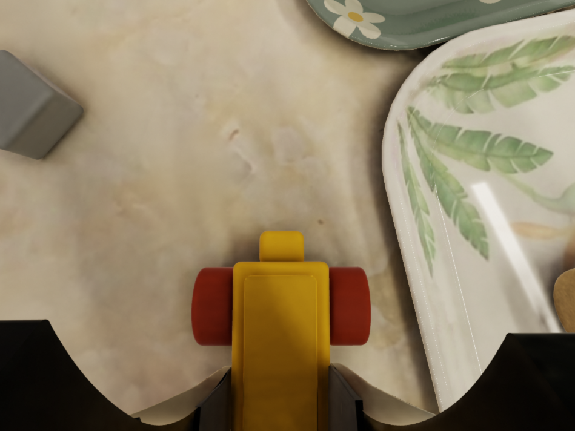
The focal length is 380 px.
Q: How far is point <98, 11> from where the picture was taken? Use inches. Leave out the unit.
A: 7
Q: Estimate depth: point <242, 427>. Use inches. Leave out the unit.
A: 5
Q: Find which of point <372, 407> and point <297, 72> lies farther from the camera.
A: point <297, 72>
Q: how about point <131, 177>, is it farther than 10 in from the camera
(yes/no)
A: No.
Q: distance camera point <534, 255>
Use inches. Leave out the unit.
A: 6
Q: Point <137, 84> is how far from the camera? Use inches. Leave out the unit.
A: 7
